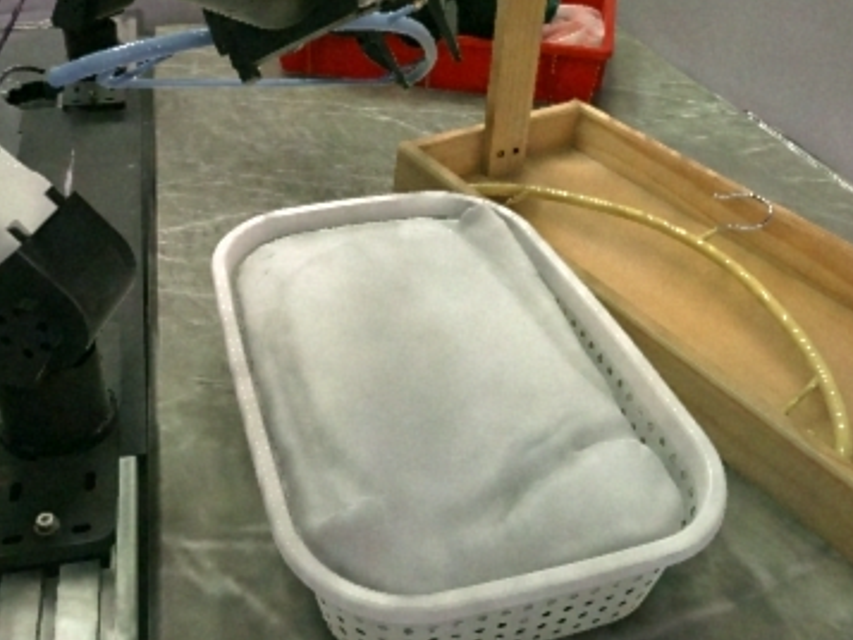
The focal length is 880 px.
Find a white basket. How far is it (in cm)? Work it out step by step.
Position in the image: (641, 376)
Edge pixels: (253, 465), (652, 365)
Apparent size = sqrt((652 - 253)^2 + (465 - 365)^2) = 411 px
True size ≈ 24.1 cm
Depth = focal length * true size / apparent size = 880 * 24.1 / 411 = 51.6 cm
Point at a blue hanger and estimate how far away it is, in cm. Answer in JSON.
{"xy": [106, 58], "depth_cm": 49.6}
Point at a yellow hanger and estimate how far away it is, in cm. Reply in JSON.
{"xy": [772, 309], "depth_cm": 66.8}
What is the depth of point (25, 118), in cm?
100.9
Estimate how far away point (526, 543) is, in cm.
42.8
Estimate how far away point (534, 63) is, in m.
0.859
